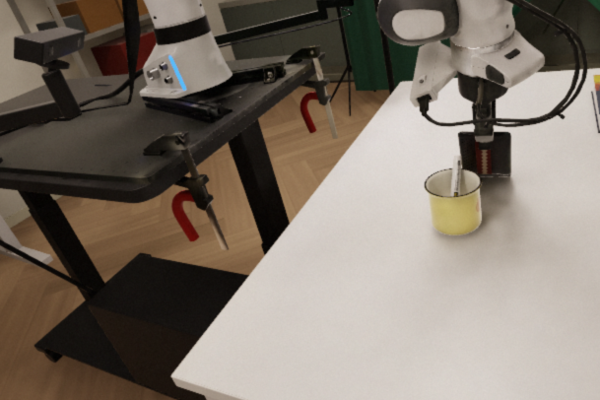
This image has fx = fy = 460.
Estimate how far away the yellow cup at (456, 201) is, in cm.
77.0
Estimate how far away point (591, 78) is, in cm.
124.4
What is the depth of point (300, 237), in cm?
90.5
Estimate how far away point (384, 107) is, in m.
1.390
